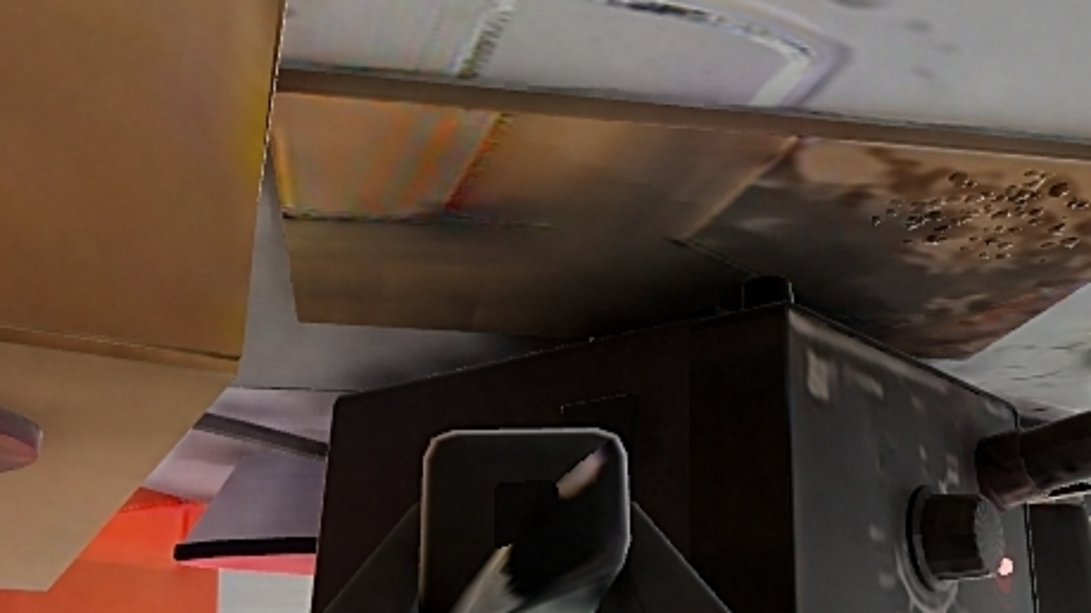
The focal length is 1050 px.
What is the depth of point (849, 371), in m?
0.211
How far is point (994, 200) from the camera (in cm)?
18.6
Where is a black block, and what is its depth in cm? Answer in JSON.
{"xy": [538, 554], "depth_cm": 8.8}
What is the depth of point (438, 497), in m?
0.090
